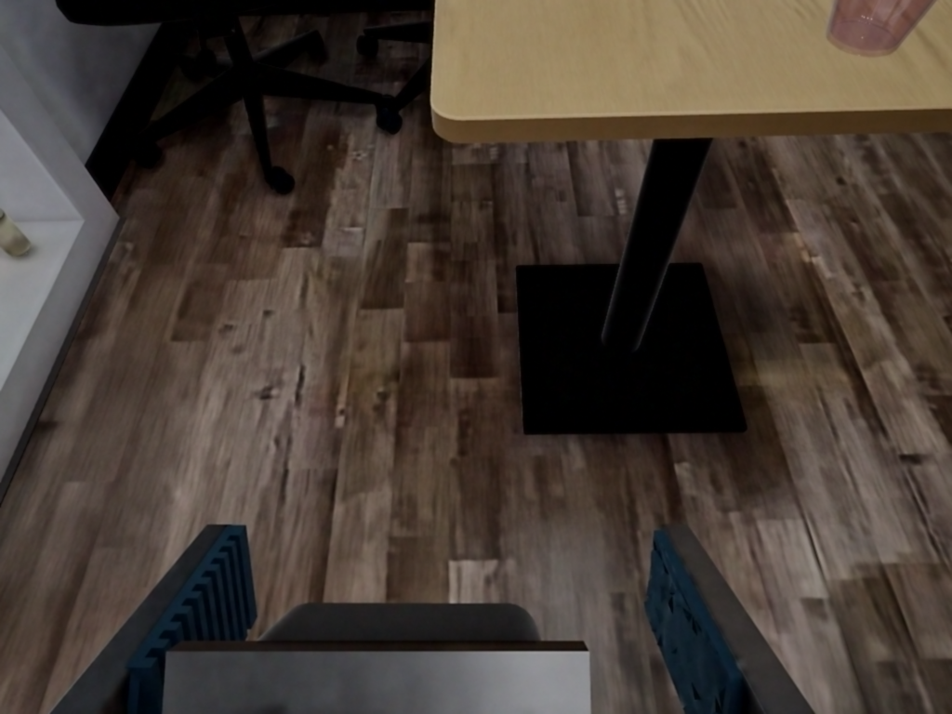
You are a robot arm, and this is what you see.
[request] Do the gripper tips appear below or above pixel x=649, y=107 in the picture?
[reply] below
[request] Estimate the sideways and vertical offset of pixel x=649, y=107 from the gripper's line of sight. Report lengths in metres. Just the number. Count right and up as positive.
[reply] (+0.132, +0.135)
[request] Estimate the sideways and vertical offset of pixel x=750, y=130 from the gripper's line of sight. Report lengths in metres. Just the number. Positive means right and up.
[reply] (+0.209, +0.120)
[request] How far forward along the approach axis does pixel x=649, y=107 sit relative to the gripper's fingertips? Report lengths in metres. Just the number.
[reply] 0.351
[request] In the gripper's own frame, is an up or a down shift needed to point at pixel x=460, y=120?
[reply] up
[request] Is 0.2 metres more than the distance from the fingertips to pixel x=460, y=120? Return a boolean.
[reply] false
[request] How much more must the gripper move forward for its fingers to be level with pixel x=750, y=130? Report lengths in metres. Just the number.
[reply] 0.356
